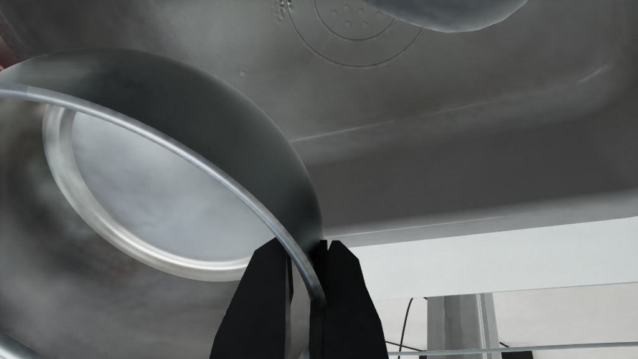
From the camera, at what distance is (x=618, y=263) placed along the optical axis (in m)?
0.19

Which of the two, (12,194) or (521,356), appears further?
(521,356)

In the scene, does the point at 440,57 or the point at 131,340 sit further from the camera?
the point at 440,57

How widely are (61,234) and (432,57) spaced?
0.550 ft

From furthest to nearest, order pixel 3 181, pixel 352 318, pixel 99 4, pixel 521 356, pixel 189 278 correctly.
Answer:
pixel 521 356 → pixel 99 4 → pixel 189 278 → pixel 3 181 → pixel 352 318

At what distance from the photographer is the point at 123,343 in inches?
6.22

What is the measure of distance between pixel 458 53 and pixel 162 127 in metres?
0.16

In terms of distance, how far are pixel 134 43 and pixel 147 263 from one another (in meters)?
0.11

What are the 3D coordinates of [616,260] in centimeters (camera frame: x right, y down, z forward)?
(12.3, 3.3, 18.9)

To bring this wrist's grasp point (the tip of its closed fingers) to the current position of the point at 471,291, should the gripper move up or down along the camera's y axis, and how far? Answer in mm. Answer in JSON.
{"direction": "down", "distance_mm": 31}

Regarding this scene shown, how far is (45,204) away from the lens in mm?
157

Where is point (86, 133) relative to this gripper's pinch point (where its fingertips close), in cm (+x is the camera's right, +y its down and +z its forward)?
(-7.1, -3.7, 2.6)

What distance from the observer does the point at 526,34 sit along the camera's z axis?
0.19 m

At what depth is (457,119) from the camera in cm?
22.0

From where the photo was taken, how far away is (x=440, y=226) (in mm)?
186

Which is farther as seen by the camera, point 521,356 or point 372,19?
point 521,356

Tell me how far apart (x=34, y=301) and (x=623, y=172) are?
0.700 feet

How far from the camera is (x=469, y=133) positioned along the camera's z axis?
0.22 metres

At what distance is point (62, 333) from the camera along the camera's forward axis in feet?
0.50

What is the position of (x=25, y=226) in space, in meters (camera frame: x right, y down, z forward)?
(-0.099, 0.016, 0.153)

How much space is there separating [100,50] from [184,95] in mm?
25

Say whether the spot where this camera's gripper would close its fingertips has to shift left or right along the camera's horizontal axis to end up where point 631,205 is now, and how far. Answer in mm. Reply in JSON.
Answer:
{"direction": "right", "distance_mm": 115}

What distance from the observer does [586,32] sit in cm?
18.9

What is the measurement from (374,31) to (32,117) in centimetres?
13.9

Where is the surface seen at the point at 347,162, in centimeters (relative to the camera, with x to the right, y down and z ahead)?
(1.5, -0.8, 23.3)

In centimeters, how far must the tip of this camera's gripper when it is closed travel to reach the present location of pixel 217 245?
5.7

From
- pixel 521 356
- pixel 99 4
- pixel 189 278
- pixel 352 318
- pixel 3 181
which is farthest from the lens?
pixel 521 356
